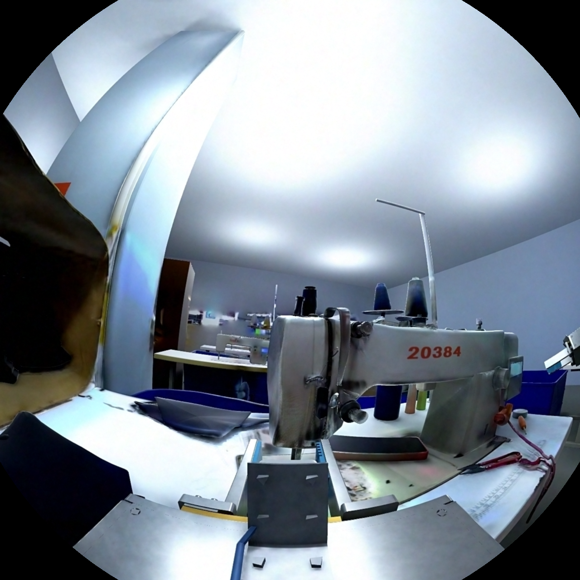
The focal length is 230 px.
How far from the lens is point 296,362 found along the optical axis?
21.5cm

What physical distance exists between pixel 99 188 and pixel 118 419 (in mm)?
768

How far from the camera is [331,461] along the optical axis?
0.390 feet

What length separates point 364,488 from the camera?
0.21 meters

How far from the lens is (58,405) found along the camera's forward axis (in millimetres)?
233

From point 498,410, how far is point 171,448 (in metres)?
0.58

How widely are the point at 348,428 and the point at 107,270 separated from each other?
67.9 centimetres

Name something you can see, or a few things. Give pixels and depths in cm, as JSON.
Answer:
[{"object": "white sewing machine", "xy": [323, 362], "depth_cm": 21.9}, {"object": "phone", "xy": [349, 450], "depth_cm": 30.1}, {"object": "thread cone", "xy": [379, 302], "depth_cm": 68.0}]

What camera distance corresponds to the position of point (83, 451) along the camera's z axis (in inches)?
5.64

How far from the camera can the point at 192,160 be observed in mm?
1176

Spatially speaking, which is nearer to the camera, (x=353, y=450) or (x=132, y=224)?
(x=353, y=450)

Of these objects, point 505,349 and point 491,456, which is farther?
point 505,349

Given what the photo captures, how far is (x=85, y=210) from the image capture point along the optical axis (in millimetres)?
559

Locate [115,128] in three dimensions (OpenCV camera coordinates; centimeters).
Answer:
(-75.5, -69.8, 62.9)

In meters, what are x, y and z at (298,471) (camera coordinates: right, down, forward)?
(0.003, 0.060, 0.060)

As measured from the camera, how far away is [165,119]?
2.188 ft

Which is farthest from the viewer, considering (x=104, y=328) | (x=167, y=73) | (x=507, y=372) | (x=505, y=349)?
(x=167, y=73)

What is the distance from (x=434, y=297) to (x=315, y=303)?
62.0cm
